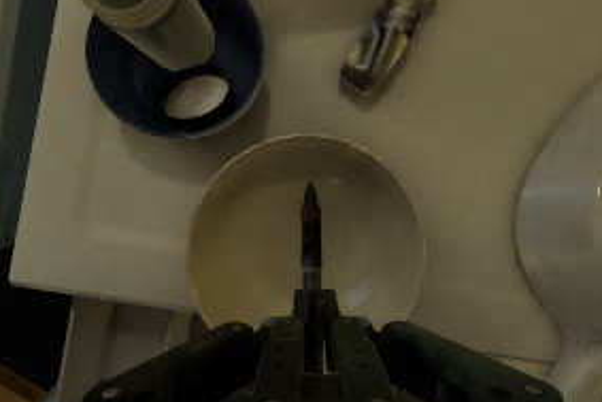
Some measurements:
- the translucent jar at [181, 35] left-right offset from the gripper axis: Left by 7.4 cm
- lateral gap from the fingertips to the jar lid at [196, 103]: Left by 7.7 cm
- the translucent jar at [181, 35] z distance from camera: 22.2 cm
